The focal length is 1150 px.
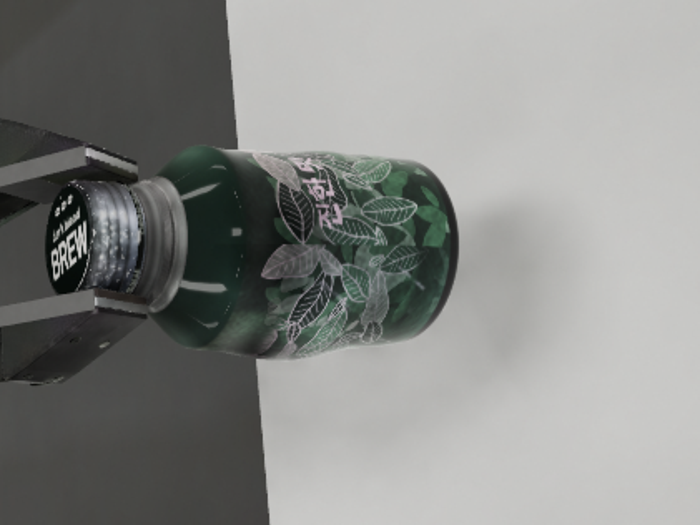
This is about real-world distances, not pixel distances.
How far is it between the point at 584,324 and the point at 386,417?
0.12 metres

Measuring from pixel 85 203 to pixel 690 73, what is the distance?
0.689 feet

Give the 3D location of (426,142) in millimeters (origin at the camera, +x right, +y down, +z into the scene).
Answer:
(33, -53, 509)

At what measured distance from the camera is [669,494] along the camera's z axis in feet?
1.32

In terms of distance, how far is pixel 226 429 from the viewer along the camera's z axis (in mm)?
2189

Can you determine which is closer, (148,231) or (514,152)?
(148,231)

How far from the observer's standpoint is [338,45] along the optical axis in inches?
22.20

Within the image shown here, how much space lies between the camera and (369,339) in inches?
15.46

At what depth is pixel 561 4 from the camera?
0.45m

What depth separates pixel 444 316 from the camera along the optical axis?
495 millimetres

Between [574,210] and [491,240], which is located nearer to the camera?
[574,210]

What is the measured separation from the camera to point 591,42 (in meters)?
0.44

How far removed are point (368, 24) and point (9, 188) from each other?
0.25 m

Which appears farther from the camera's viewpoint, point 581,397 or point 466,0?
point 466,0

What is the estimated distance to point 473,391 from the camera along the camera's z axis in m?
0.48

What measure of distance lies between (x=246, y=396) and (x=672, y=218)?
177.5 cm

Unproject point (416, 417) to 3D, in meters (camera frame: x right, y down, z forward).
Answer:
(0.028, 0.068, 0.508)

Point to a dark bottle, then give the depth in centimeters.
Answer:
[361, 269], 36.6 centimeters
